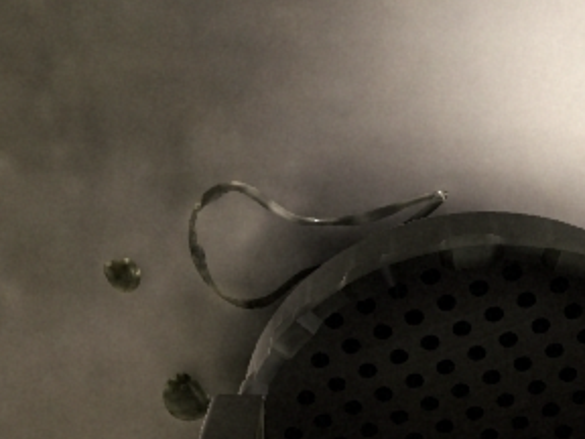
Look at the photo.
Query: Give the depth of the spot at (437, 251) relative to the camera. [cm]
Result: The camera is 14.3 cm from the spot at (437, 251).
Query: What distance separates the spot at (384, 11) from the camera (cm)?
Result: The depth is 14.4 cm.
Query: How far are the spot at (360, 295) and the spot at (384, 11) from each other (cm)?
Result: Best guess: 3.7 cm.
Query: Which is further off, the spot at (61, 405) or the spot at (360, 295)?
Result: The farther one is the spot at (61, 405).
